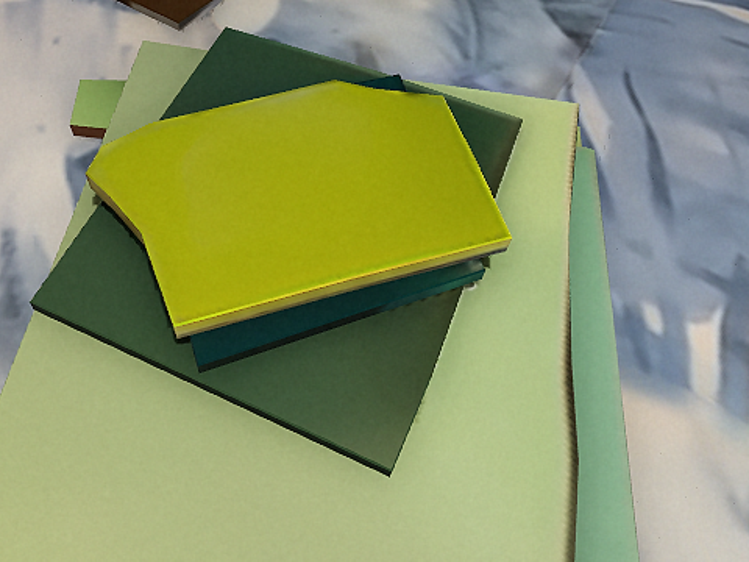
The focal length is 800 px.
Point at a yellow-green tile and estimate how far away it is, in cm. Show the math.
Pixel: (200, 208)
Edge pixels: (137, 238), (469, 149)
Apparent size = sqrt((469 - 137)**2 + (238 - 149)**2) = 344 px
Actual size ~ 6.3 cm
Distance from the camera = focal length * actual size / apparent size = 800 * 6.3 / 344 = 14.7 cm
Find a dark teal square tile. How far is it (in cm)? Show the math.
Pixel: (255, 330)
Edge pixels: (193, 354), (480, 259)
Apparent size = sqrt((480 - 193)**2 + (354 - 259)**2) = 302 px
Actual size ~ 5.4 cm
Distance from the camera = focal length * actual size / apparent size = 800 * 5.4 / 302 = 14.3 cm
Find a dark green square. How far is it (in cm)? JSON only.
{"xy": [339, 403], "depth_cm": 13.5}
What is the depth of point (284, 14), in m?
0.212
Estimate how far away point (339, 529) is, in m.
0.129
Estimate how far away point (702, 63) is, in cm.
20.9
